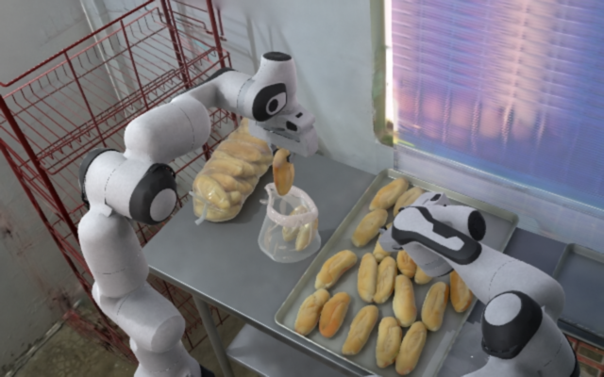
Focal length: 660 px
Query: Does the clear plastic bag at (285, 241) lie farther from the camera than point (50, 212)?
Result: No
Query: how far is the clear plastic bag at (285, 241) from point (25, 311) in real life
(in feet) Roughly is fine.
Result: 5 ft
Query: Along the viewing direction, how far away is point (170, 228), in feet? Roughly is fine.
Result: 7 ft
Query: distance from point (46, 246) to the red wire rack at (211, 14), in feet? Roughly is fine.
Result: 4 ft
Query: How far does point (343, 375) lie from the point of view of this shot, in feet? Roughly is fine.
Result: 8 ft
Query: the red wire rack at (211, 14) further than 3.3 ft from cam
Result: Yes
